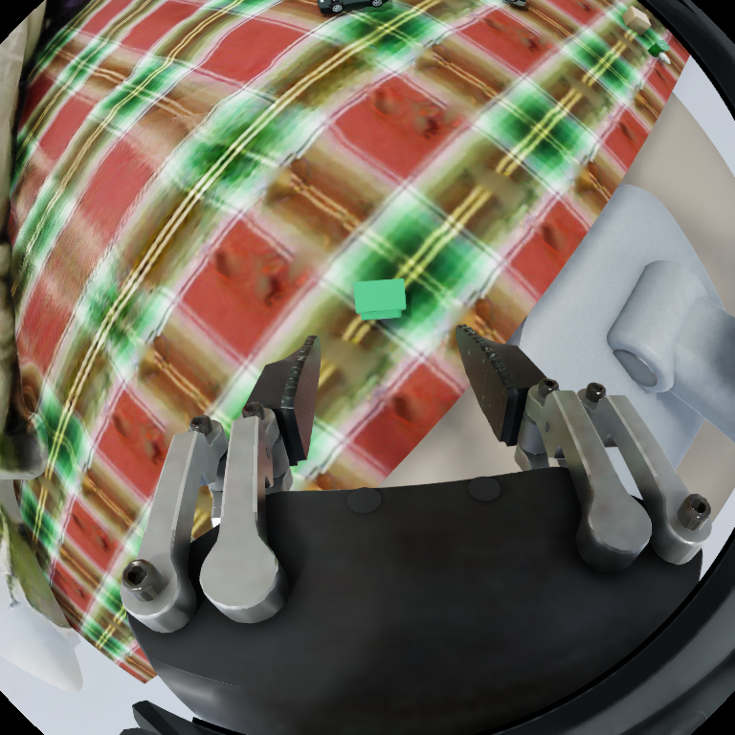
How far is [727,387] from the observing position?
11.48 inches

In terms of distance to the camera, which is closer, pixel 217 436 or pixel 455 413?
pixel 217 436

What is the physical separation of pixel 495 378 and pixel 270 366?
0.07 m

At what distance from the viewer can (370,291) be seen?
0.612 feet

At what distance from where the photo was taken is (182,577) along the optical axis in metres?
0.03

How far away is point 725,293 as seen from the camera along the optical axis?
701mm

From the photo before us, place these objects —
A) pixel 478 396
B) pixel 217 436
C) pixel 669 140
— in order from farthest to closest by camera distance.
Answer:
pixel 669 140 > pixel 478 396 > pixel 217 436

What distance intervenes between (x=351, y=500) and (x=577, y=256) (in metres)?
0.59

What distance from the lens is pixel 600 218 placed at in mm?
462

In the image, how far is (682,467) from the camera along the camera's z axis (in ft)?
2.58

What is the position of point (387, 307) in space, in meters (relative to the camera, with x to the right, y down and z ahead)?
(0.011, -0.034, 0.188)

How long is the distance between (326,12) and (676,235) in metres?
0.72

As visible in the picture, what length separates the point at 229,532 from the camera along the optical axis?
40mm

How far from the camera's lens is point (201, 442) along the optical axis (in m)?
0.06

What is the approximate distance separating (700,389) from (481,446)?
1.693ft

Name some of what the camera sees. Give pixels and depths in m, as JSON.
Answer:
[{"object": "green toy block", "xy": [377, 293], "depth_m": 0.187}]

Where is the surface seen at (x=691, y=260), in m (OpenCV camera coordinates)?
(0.686, -0.226, 0.452)

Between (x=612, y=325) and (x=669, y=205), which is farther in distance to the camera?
(x=669, y=205)
